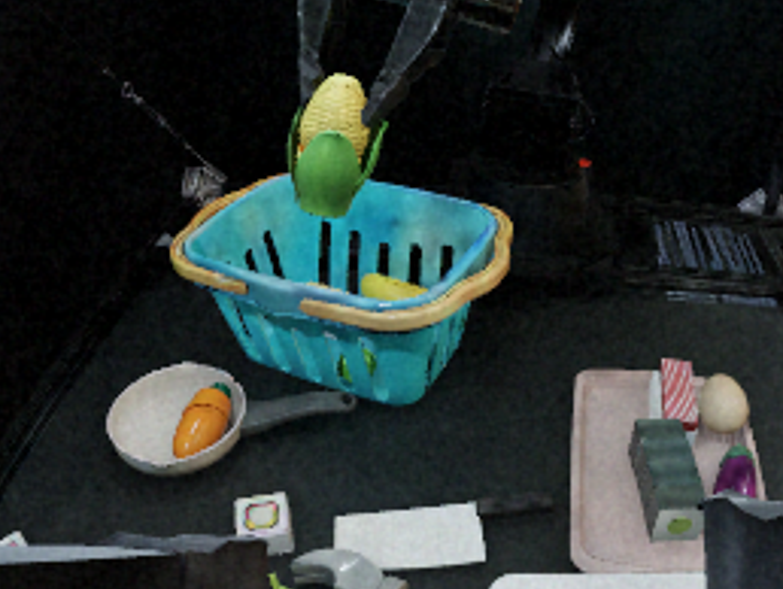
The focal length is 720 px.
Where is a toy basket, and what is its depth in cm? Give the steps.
Location: (277, 211)
Opposite edges: (173, 242), (467, 311)
Apparent span = √((467 − 173)² + (311 − 242)²) = 302 px
Real span ≈ 26.0 cm
Distance = focal length × real span / apparent span = 720 × 26.0 / 302 = 62.0 cm
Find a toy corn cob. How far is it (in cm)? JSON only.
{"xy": [323, 189], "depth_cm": 38.5}
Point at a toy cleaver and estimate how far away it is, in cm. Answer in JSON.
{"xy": [359, 532], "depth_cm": 50.0}
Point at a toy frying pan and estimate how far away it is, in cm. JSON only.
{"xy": [147, 441], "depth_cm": 56.1}
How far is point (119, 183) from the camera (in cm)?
71.9
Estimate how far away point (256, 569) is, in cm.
9.5
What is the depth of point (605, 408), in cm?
60.3
